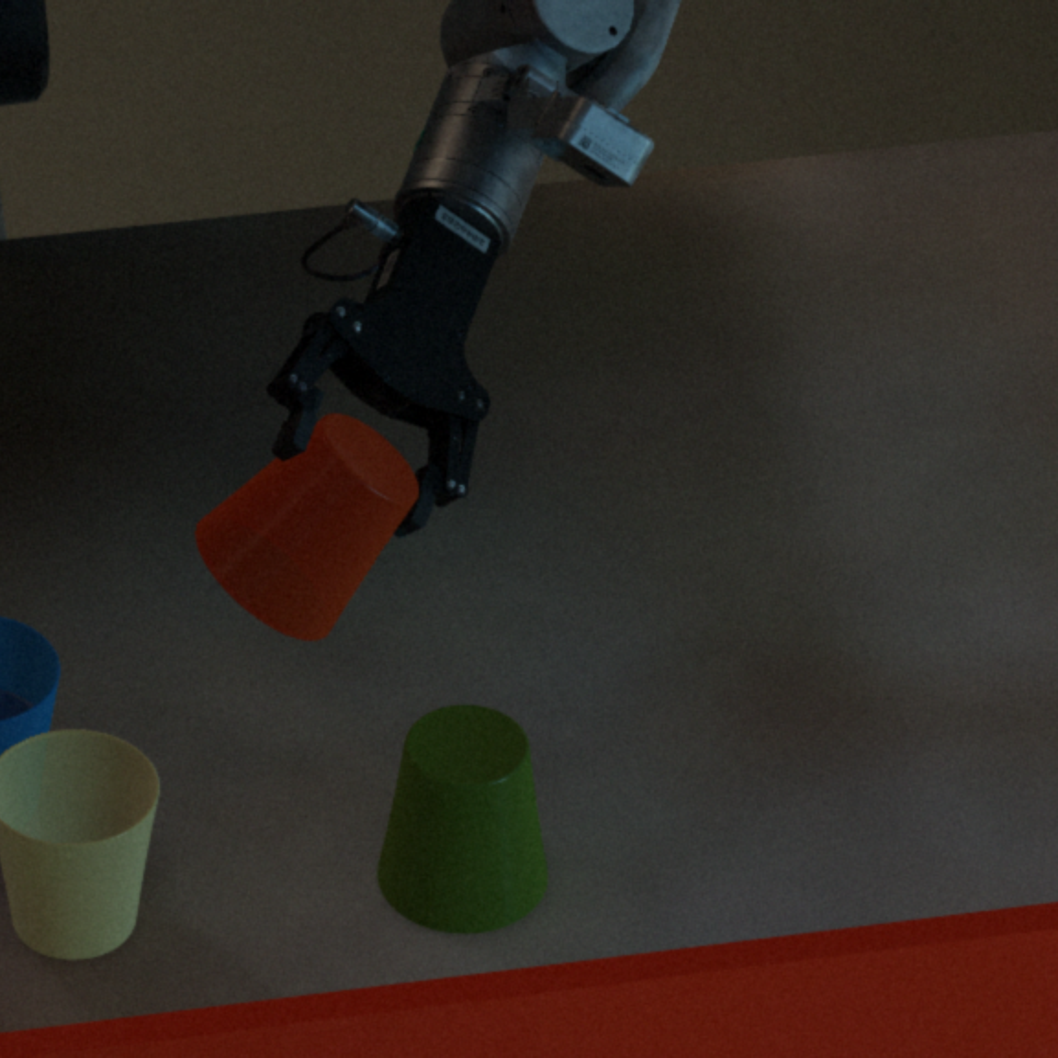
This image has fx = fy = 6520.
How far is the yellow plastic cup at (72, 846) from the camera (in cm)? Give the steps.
Real size ≈ 10.4 cm
Edge pixels: (72, 729), (72, 960)
Apparent size = 960 − 729 = 231 px
Depth = focal length × real size / apparent size = 6520 × 10.4 / 231 = 293.5 cm
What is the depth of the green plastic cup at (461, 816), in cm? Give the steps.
Real size ≈ 10.3 cm
Edge pixels: (461, 705), (461, 932)
Apparent size = 932 − 705 = 227 px
Depth = focal length × real size / apparent size = 6520 × 10.3 / 227 = 295.8 cm
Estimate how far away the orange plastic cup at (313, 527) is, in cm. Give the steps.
Real size ≈ 10.2 cm
Edge pixels: (238, 603), (394, 447)
Apparent size = √((394 − 238)² + (603 − 447)²) = 221 px
Depth = focal length × real size / apparent size = 6520 × 10.2 / 221 = 300.9 cm
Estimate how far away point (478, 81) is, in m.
3.01
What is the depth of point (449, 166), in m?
2.99
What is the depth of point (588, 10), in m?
3.03
